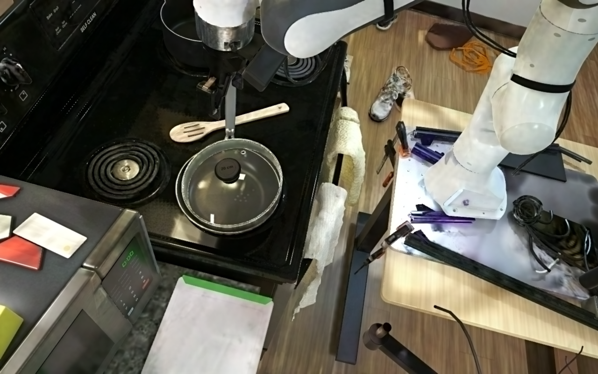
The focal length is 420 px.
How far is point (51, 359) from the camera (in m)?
0.542
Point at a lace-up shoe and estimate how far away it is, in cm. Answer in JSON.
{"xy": [387, 102], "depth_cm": 234.6}
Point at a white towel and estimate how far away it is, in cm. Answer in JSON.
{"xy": [317, 237], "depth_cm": 96.0}
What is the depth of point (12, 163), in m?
0.833
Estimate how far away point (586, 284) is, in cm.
87.3
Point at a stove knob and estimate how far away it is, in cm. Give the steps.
Pixel: (10, 68)
Edge pixels: (2, 80), (23, 67)
Apparent size = √((23 − 2)² + (80 − 67)²) = 25 px
Actual size ≈ 4.0 cm
Depth = focal length × actual size / apparent size = 420 × 4.0 / 25 = 67.2 cm
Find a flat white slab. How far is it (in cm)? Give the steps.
Pixel: (45, 228)
Edge pixels: (23, 222), (78, 248)
Apparent size = √((78 − 23)² + (248 − 222)²) = 61 px
Actual size ≈ 8.7 cm
Depth = focal length × actual size / apparent size = 420 × 8.7 / 61 = 59.9 cm
